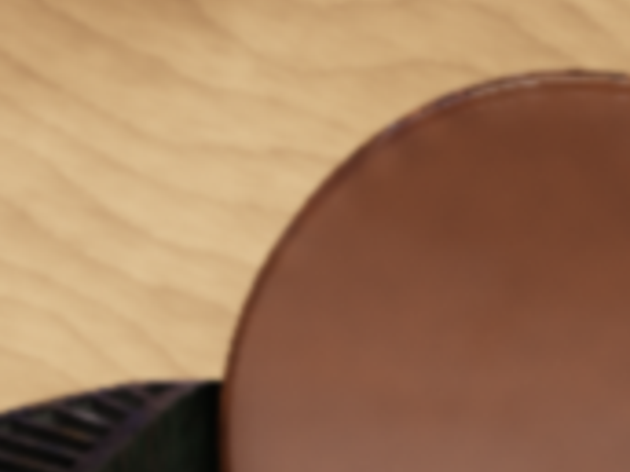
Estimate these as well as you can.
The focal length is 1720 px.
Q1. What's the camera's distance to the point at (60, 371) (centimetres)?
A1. About 23.9 cm

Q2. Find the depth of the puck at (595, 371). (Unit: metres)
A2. About 0.140 m

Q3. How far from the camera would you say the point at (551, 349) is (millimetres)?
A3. About 140 mm

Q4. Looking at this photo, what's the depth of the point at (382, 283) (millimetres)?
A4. About 141 mm

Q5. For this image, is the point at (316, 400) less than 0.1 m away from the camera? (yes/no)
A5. No

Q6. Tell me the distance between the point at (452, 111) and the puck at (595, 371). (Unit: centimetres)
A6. About 2.4 cm

